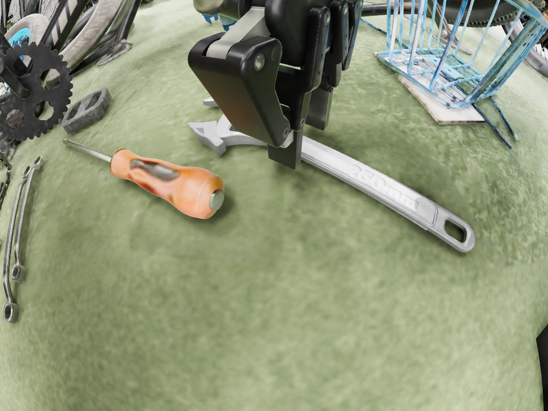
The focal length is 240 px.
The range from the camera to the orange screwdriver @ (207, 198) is 14.0 centimetres.
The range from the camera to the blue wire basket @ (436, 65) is 25.3 centimetres.
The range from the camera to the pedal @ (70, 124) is 22.1 centimetres.
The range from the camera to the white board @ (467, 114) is 20.9 centimetres.
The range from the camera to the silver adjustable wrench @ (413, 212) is 14.8 centimetres.
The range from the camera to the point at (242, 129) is 11.6 centimetres.
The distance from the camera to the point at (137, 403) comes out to 9.8 centimetres.
